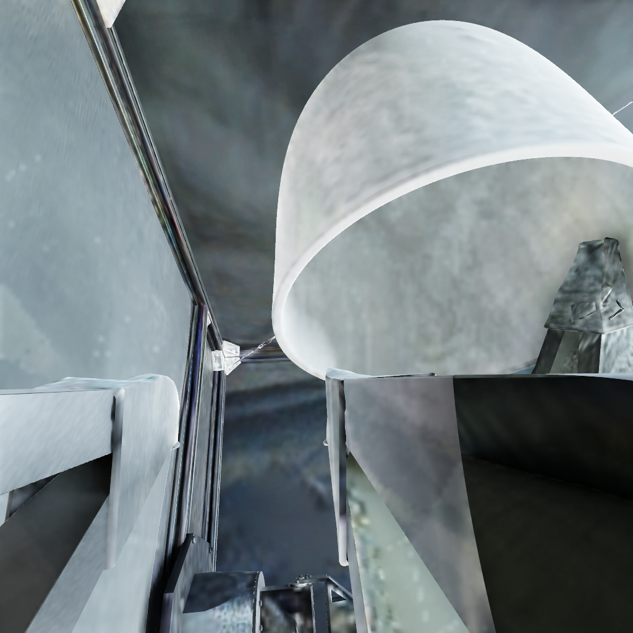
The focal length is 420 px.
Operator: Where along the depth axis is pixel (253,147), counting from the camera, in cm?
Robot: ~47.5 cm
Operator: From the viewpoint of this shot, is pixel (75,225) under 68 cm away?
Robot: Yes
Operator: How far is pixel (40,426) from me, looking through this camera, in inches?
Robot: ~1.8 in
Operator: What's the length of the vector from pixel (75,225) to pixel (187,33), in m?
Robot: ~0.208 m
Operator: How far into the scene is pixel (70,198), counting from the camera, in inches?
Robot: ~11.9 in
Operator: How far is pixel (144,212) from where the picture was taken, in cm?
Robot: ~45.5 cm
